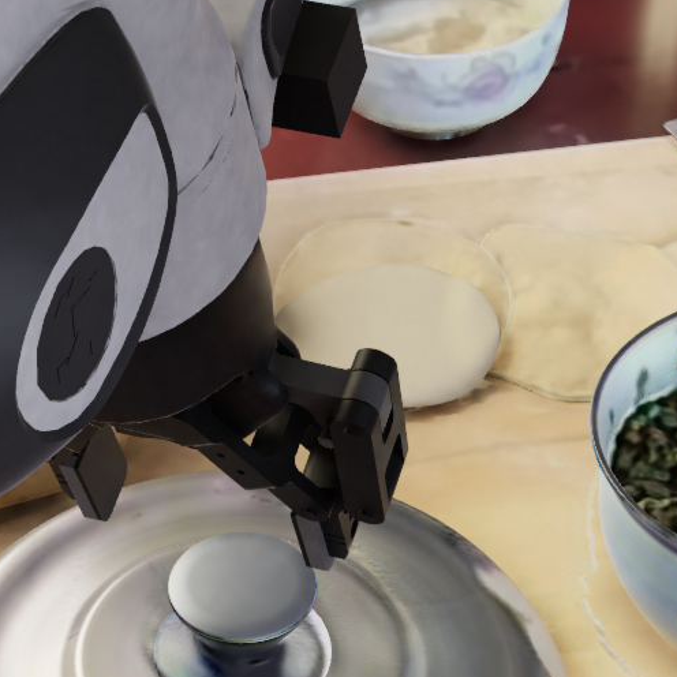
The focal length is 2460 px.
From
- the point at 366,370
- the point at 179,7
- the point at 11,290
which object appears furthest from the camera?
the point at 366,370

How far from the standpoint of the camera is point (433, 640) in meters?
0.847

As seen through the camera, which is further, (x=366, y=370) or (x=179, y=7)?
(x=366, y=370)

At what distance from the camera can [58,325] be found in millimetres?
490

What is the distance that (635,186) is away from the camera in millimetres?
1093

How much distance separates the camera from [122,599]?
848 mm

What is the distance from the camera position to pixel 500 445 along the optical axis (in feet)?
3.164

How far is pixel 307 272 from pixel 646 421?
0.696 feet

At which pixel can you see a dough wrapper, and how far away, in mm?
[455,255], 1054 mm

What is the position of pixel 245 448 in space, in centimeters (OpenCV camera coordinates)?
(-2.6, 3.1, 69.5)

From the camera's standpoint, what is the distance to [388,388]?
677 millimetres

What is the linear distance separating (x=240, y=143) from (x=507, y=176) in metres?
0.512

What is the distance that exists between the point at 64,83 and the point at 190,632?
1.201ft

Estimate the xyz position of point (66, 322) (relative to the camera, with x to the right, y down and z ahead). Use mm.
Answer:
(-54, -3, 493)

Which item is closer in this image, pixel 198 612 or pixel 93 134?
pixel 93 134

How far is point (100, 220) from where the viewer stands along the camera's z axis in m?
0.495

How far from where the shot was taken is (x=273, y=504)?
905mm

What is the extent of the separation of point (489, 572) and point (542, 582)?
0.036m
